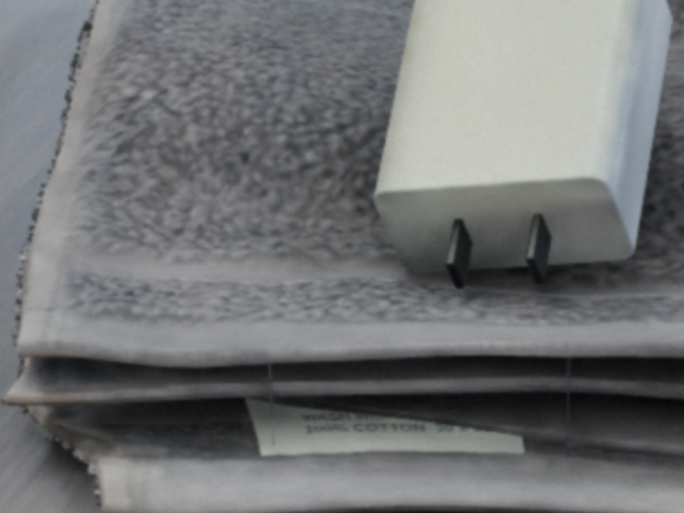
The photo places the white charger at (540, 65) at a depth of seventy-four centimetres.
The actual distance between pixel (603, 30) and the white charger at (540, 65) is close to one centimetre.
The distance from the camera to pixel (620, 32) comes out to seventy-four centimetres.
The z-distance from the camera to pixel (518, 149) is seventy-three centimetres.
The depth of pixel (608, 104) is seventy-three centimetres.
The distance from pixel (518, 149) to pixel (241, 471) is six centimetres.
